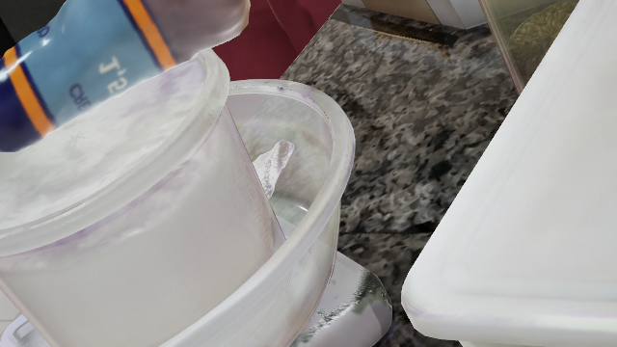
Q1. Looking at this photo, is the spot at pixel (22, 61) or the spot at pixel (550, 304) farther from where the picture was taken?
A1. spot at pixel (22, 61)

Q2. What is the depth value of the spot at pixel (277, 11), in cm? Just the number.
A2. 246.4

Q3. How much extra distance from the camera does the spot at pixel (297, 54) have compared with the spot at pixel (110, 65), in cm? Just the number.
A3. 193.9

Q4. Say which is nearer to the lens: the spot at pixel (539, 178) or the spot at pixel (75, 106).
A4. spot at pixel (539, 178)

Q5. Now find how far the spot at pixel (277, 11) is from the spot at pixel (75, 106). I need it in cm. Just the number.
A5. 190.3

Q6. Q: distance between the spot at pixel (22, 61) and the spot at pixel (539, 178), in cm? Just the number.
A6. 23.2

